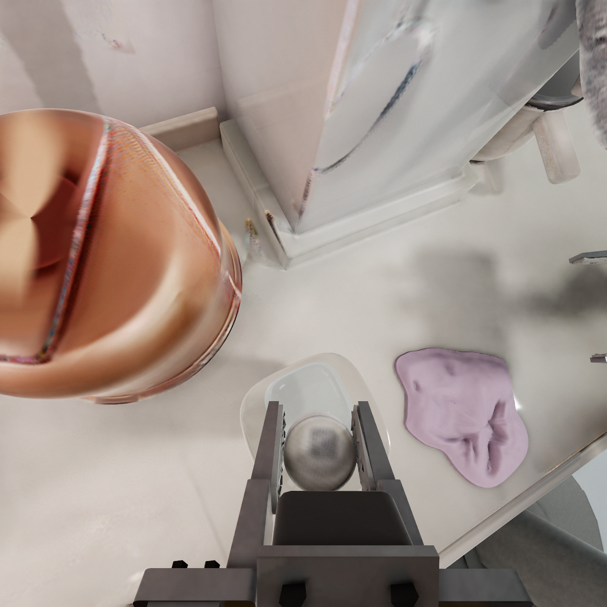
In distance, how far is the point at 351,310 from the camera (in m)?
0.414

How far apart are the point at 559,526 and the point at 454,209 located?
0.924 meters

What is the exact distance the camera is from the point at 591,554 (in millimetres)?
586

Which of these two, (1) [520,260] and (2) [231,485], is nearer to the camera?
(2) [231,485]

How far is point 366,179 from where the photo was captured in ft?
1.042

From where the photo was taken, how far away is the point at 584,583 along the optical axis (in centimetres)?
54.8

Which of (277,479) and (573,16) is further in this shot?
(573,16)

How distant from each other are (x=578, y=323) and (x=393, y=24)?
489 millimetres

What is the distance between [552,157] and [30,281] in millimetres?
521

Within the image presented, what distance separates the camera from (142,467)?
0.343 metres

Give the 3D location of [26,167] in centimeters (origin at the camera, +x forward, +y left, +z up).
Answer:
(19.9, 17.5, 8.6)

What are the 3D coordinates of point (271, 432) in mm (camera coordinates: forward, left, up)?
(124, 12, -51)

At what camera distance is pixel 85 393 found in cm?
21.2

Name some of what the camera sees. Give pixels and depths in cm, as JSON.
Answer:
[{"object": "pink cloth", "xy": [482, 435], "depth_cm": 38.1}]

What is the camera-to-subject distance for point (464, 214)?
18.50 inches

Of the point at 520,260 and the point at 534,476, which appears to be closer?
the point at 534,476

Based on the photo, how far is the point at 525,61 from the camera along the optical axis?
24.8 cm

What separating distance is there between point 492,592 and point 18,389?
25.0 centimetres
